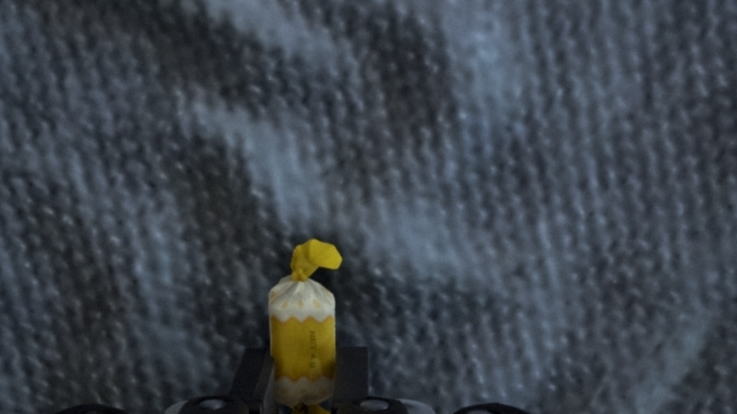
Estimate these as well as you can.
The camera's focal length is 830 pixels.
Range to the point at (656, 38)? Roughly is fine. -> 0.19 m
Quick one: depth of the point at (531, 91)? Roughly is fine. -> 0.19 m
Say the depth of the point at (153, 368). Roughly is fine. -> 0.20 m
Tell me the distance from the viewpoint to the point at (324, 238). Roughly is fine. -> 0.19 m
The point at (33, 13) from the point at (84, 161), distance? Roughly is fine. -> 0.04 m
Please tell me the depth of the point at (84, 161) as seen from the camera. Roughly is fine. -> 0.19 m
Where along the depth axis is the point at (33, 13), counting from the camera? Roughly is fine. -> 0.19 m
